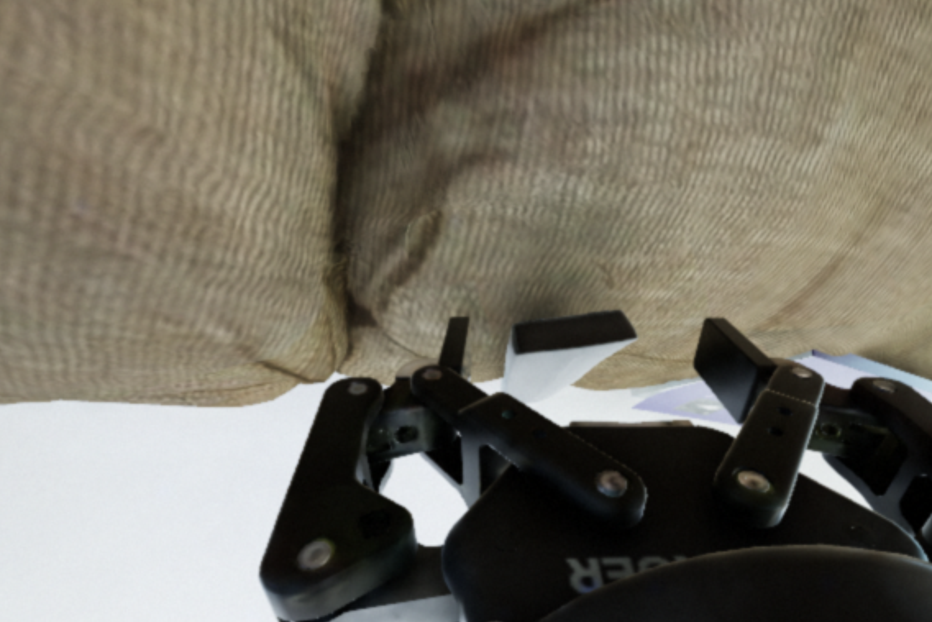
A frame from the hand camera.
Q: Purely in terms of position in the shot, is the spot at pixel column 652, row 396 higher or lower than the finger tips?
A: Lower.
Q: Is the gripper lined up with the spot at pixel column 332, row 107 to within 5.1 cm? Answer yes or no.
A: No.
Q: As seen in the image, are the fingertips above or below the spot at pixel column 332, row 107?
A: Below.
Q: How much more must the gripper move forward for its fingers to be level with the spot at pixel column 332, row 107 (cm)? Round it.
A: 3 cm.
